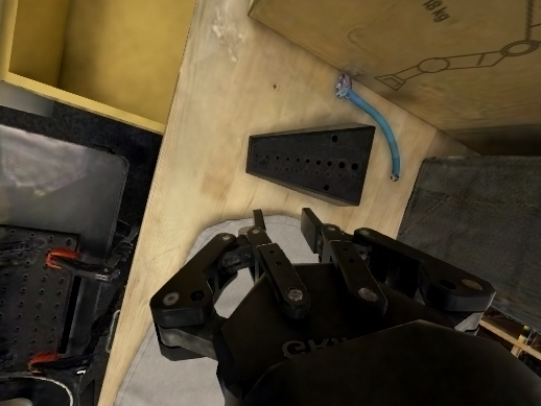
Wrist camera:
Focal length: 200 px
[request] Check whether the black wedge block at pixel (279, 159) sits less than 360 millimetres away from the jaw tips. (Y/N)
[reply] Y.
[request] Check whether the spot at pixel (154, 199) sits less than 100 millimetres away from the jaw tips. (Y/N)
[reply] N.
[request] Check whether the spot at pixel (347, 33) sits less than 180 millimetres away from the jaw tips. (Y/N)
[reply] N.
[request] Check whether the blue cord seen at (385, 127) sits less than 500 millimetres away from the jaw tips. (Y/N)
[reply] Y.
[request] Check whether the spot at pixel (229, 69) sits less than 300 millimetres away from the jaw tips. (Y/N)
[reply] Y.
